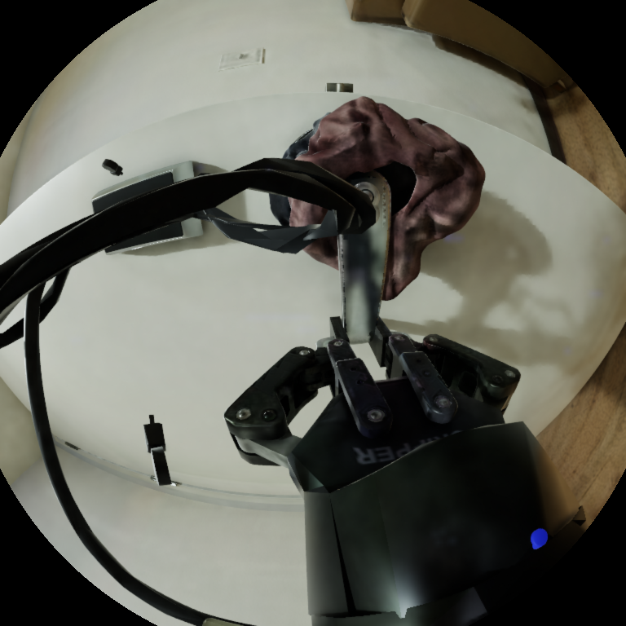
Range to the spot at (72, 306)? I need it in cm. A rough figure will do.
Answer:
20 cm
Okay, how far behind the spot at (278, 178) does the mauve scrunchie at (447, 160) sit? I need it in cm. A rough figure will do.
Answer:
4 cm
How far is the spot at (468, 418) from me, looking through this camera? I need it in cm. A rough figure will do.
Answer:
7 cm
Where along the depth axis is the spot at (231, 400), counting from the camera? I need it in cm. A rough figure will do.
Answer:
29 cm
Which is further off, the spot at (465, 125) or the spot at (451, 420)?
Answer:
the spot at (465, 125)
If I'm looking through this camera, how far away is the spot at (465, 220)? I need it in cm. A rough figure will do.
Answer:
10 cm
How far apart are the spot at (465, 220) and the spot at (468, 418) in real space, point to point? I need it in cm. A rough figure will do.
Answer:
9 cm
